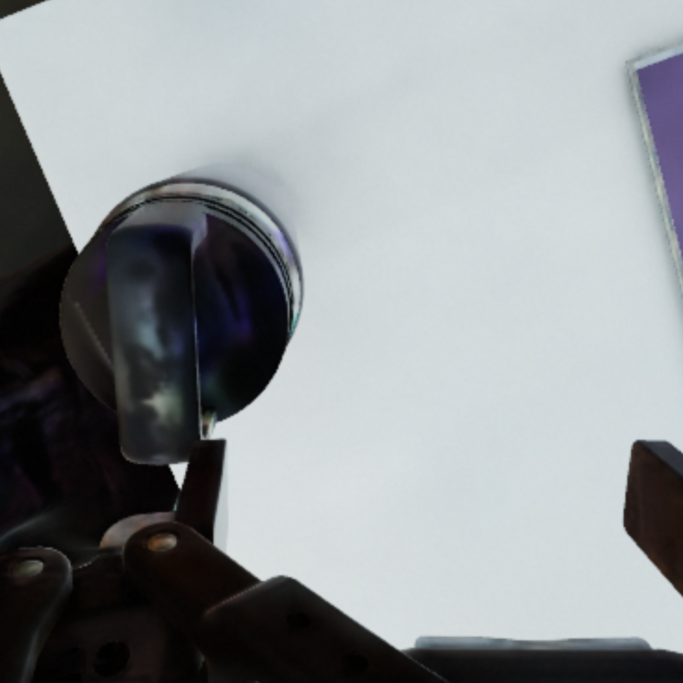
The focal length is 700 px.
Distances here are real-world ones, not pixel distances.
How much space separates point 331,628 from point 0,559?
0.164 feet

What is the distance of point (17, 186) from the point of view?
1.12 metres

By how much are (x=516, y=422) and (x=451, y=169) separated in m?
0.18

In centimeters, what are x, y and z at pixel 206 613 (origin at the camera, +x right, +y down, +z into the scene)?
(-1.7, 3.4, 8.8)

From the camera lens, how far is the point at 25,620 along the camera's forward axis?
8.6 cm

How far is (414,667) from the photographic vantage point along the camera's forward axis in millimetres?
77

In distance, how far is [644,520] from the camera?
0.15 metres

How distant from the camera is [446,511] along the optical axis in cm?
52.0

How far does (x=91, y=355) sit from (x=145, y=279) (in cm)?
5.2

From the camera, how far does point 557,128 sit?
17.71 inches

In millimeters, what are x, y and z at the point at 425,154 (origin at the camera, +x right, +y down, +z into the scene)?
(52, -120, 447)

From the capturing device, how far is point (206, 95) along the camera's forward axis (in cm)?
42.4

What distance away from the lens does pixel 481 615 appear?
21.52 inches

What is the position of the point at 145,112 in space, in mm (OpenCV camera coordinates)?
(-124, -145, 423)

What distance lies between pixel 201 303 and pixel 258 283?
1.9 cm

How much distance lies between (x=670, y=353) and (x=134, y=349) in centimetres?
42.0

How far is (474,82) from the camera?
43.7 centimetres

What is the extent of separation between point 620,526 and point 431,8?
1.246 ft
